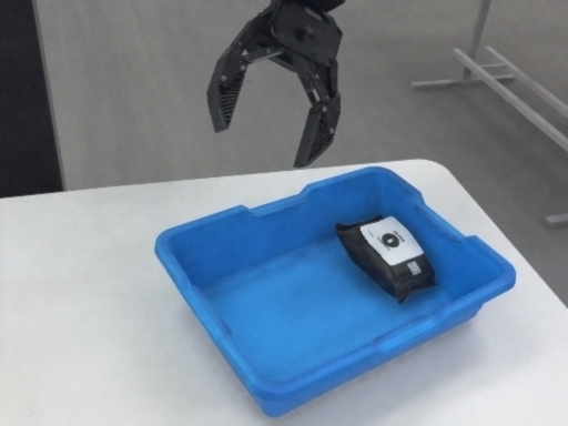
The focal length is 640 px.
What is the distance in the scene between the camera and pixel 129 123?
2.44 m

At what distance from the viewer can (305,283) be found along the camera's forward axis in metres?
0.74

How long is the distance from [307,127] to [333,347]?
0.766ft

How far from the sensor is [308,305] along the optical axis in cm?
71.3

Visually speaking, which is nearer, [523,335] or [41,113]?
[523,335]

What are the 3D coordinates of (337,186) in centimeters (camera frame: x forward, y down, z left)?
(77.9, -3.2, -6.5)

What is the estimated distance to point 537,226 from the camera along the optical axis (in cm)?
212.2

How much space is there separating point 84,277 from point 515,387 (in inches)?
18.70

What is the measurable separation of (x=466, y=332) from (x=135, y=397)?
35.6 cm

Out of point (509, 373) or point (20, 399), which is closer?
point (20, 399)

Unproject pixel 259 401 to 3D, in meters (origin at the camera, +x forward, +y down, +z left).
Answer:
(0.582, 0.170, 0.023)

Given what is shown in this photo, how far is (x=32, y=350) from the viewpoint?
639 mm

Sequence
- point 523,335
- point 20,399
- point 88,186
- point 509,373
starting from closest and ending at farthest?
point 20,399, point 509,373, point 523,335, point 88,186

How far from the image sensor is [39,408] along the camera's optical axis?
587mm

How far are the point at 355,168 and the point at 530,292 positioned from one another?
30.6 cm

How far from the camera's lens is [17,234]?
2.531ft

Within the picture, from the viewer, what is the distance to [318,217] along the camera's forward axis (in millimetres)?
783
